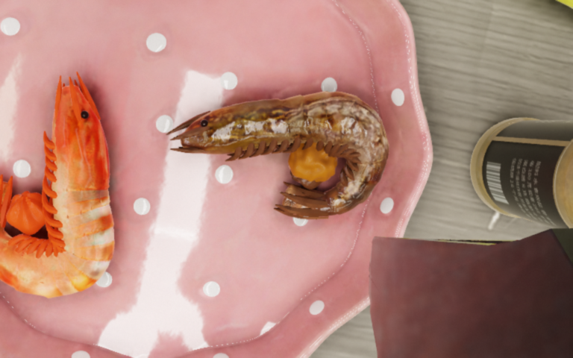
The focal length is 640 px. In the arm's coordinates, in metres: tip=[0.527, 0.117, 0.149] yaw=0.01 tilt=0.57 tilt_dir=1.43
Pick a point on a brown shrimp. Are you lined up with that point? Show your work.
Brown shrimp: pixel (318, 138)
Where the gripper would land: (202, 162)
Gap right in the picture ≈ 0.042 m
Gap up in the picture ≈ 0.010 m
Picture right, in the arm's axes = (cos(yaw), sin(yaw)) = (cos(0.01), sin(0.01)) = (1.000, 0.010)
Picture up, in the arm's axes = (-sin(yaw), cos(yaw)) = (-0.010, 1.000)
Move = gap right * picture right + gap up * picture up = 0.042 * (1.000, 0.010) + 0.010 * (-0.010, 1.000) = (0.042, 0.010) m
New position = tip + move = (0.527, 0.117) + (0.042, 0.010) = (0.569, 0.127) m
Length of the move = sqrt(0.042^2 + 0.010^2) = 0.043 m
Lined up (within 0.02 m)? 0.043 >= 0.02, so no
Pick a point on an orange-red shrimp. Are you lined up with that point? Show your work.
Orange-red shrimp: pixel (92, 242)
Where the gripper would land: (202, 162)
Gap right in the picture ≈ -0.038 m
Gap up in the picture ≈ -0.028 m
Picture right, in the arm's axes = (cos(yaw), sin(yaw)) = (cos(0.01), sin(0.01)) = (1.000, 0.010)
Picture up, in the arm's axes = (-sin(yaw), cos(yaw)) = (-0.010, 1.000)
Move = gap right * picture right + gap up * picture up = -0.038 * (1.000, 0.010) + (-0.028) * (-0.010, 1.000) = (-0.038, -0.028) m
New position = tip + move = (0.527, 0.117) + (-0.038, -0.028) = (0.489, 0.089) m
Length of the move = sqrt((-0.038)^2 + (-0.028)^2) = 0.047 m
Lined up (within 0.02 m)? 0.047 >= 0.02, so no
